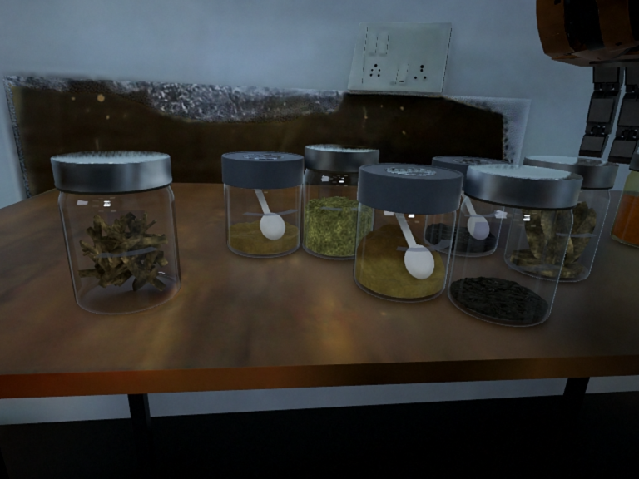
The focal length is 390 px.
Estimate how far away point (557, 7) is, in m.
0.275
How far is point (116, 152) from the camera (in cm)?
31.3
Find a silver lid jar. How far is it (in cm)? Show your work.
Location: (496, 274)
Edge pixels: (499, 324), (517, 208)
Size in the image = √((517 - 499)² + (324 - 208)²) = 117 px
True size ≈ 9.1 cm
Depth = focal length × true size / size in the image = 390 × 9.1 / 117 = 30.3 cm
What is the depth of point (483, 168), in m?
0.306
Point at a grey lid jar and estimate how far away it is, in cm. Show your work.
Location: (398, 255)
Edge pixels: (354, 250), (449, 258)
Size in the image = √((449 - 354)² + (258 - 250)²) = 95 px
True size ≈ 8.3 cm
Depth = focal length × true size / size in the image = 390 × 8.3 / 95 = 34.1 cm
